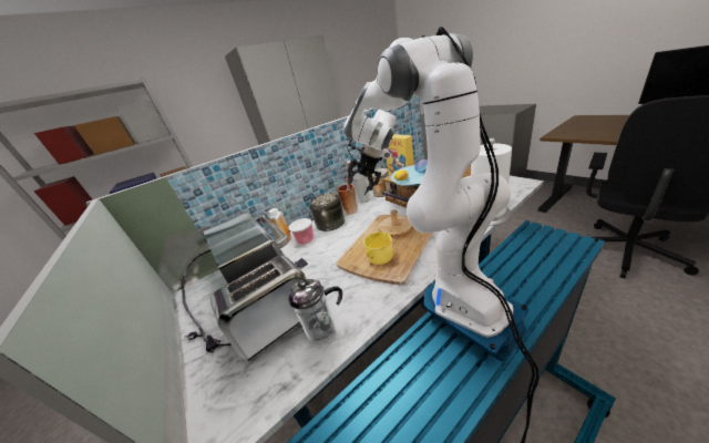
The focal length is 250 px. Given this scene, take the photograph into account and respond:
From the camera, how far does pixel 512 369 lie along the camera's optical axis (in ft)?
2.132

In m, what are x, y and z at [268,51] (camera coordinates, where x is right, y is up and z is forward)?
(-0.786, 1.557, 2.333)

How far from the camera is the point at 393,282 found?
2.923ft

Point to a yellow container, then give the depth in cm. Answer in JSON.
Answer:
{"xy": [382, 243], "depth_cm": 103.0}

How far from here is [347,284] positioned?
0.946 m

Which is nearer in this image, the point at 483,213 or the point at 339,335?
the point at 483,213

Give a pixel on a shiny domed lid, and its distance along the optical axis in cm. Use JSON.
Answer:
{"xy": [306, 297], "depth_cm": 67.1}

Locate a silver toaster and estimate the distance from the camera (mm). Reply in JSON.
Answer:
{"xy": [245, 305], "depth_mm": 689}

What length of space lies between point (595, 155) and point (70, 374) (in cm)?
262.7

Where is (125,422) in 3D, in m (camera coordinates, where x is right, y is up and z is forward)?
(-0.400, -0.351, 0.446)

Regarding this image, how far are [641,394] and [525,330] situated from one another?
107.5 centimetres

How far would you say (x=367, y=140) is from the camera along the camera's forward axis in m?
0.942

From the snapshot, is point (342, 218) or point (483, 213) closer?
point (483, 213)

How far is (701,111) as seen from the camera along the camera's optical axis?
118.2cm

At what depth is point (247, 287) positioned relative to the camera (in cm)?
74.1

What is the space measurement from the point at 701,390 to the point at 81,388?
7.170 ft

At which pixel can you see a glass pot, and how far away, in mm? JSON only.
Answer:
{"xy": [317, 320], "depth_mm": 707}

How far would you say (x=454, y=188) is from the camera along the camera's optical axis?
0.555m

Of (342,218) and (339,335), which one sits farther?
(342,218)

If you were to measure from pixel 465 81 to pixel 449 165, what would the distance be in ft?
0.523

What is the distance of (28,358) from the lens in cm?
34.0

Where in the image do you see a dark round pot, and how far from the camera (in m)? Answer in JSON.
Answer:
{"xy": [324, 220], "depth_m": 1.261}
